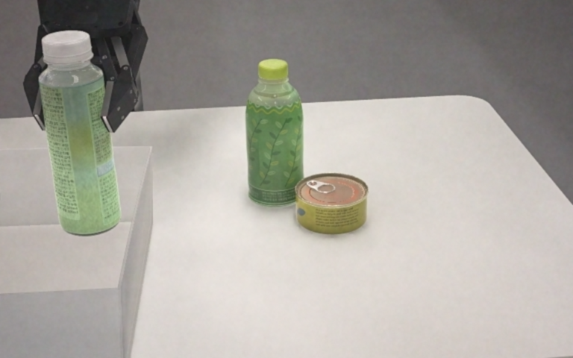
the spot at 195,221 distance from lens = 921 mm.
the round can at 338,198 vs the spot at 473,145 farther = The spot at 473,145.
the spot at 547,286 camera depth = 803 mm.
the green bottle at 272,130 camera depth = 899 mm.
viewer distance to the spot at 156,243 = 882 mm.
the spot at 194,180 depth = 1007 mm.
